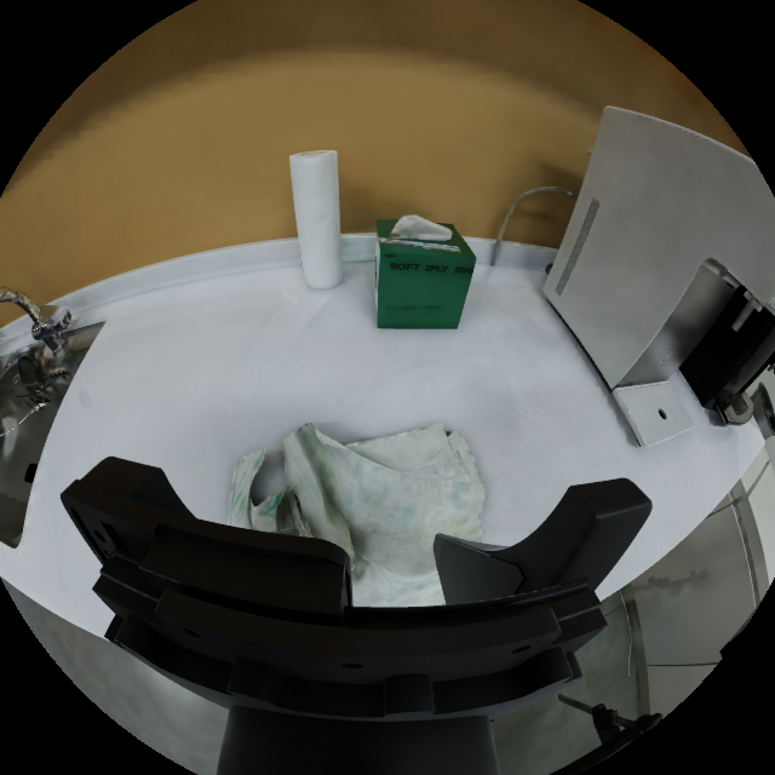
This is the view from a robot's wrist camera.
sideways alignment to the spot at (x=689, y=271) - right 0.347 meters
the silver water dispenser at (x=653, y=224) left/right of gripper - right
forward gripper travel left to the white paper towel roll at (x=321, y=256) - 0.341 meters
the green tissue box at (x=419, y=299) side-to-side offset from the fingertips - right 0.059 meters
gripper centering move for the white tissue @ (x=413, y=224) - right 0.049 meters; up 0.196 meters
tip-to-spot at (x=392, y=332) offset - right 0.026 meters; up 0.055 meters; forward 0.293 meters
in-plane offset from the tool axis to the white paper towel roll - left 0.078 meters; up 0.165 meters
